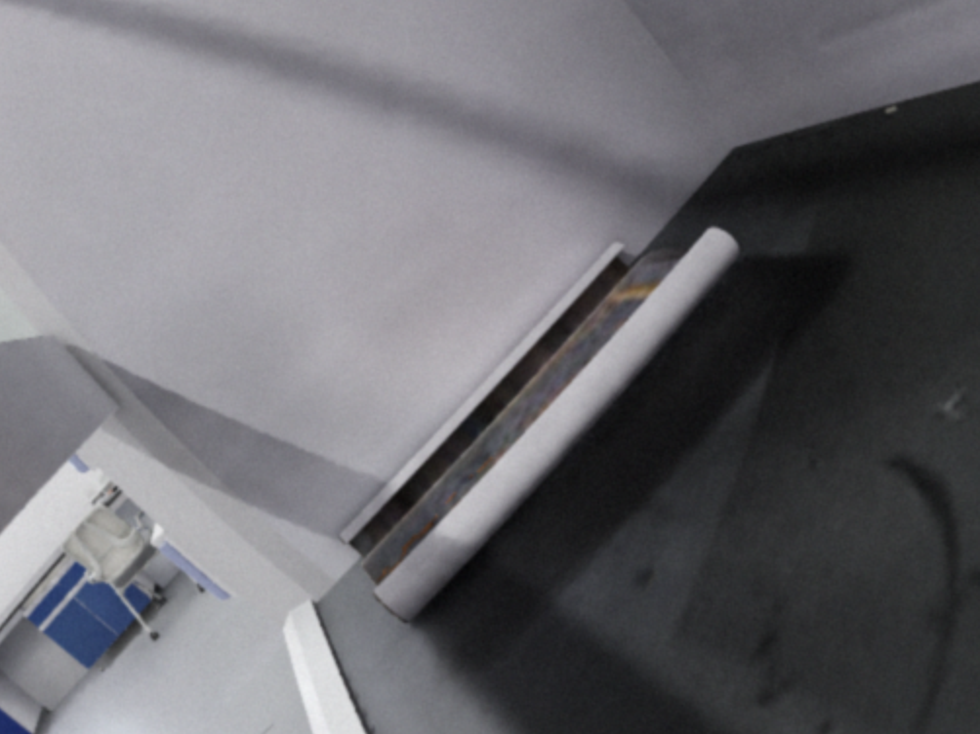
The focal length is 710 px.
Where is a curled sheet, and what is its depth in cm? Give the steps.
Location: (582, 348)
Edge pixels: (372, 580), (683, 250)
Size in pixels = √((683 − 372)² + (580 − 250)²) = 453 px
True size ≈ 41.7 cm
Distance from the camera = focal length × true size ÷ size in pixels = 710 × 41.7 ÷ 453 = 65.4 cm
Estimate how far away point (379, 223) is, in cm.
68.0
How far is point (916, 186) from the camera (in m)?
0.497
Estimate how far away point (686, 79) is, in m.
0.832
